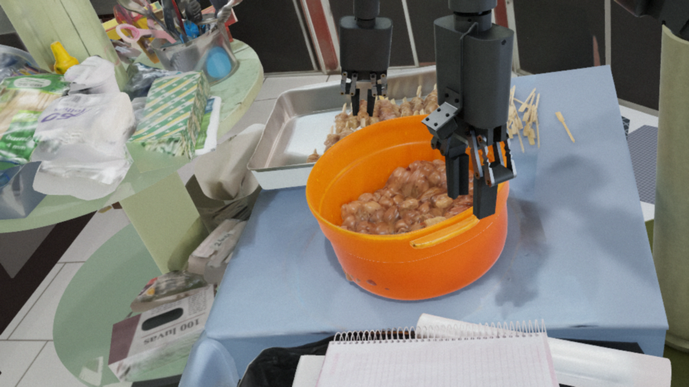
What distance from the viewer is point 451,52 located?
2.100ft

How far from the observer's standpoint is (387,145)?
106.6cm

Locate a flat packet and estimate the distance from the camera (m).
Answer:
(201, 148), 0.891 m

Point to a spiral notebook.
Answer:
(486, 370)

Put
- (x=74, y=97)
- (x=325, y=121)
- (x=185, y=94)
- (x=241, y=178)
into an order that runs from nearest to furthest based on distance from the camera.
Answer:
(x=74, y=97), (x=185, y=94), (x=241, y=178), (x=325, y=121)

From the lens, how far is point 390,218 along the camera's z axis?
3.332ft

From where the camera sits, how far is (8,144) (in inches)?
31.78

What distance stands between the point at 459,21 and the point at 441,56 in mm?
52

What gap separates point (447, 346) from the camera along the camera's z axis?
2.521 ft

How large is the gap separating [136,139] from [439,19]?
0.434m

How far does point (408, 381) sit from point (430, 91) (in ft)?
2.579

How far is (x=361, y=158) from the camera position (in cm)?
105.9

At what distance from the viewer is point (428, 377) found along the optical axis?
2.364 ft

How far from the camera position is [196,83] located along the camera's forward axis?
0.956 metres

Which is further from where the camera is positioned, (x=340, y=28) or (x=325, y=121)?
(x=325, y=121)

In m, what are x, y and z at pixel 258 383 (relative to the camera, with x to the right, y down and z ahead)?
(-0.114, 0.251, 0.831)

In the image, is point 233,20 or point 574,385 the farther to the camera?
point 233,20

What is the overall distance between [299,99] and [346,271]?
23.37 inches

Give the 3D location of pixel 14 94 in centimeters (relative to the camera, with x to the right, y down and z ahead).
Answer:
(-46.4, -13.9, 88.7)
